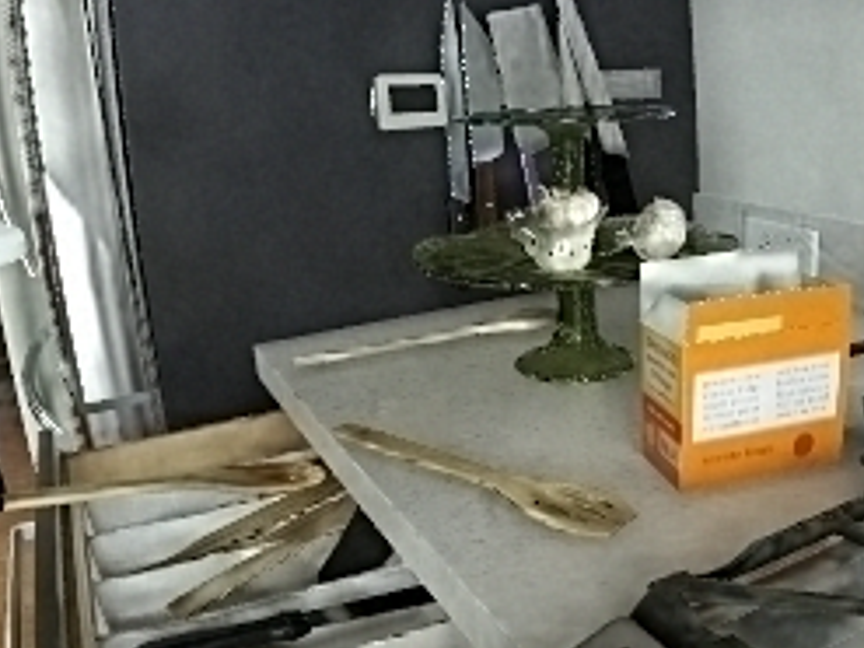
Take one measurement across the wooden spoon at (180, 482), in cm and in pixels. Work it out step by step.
Real size ≈ 25.8 cm
Edges: (4, 495), (324, 473)
Apparent size = √((324 − 4)² + (495 − 473)²) = 321 px
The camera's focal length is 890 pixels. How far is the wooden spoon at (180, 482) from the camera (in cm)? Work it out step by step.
Distance = focal length × real size / apparent size = 890 × 25.8 / 321 = 71.5 cm
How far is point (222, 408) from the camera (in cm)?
102.0
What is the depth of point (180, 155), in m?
0.931
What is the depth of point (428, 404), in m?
0.788
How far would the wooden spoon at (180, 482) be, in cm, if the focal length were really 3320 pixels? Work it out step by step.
Distance = focal length × real size / apparent size = 3320 × 25.8 / 321 = 266.8 cm
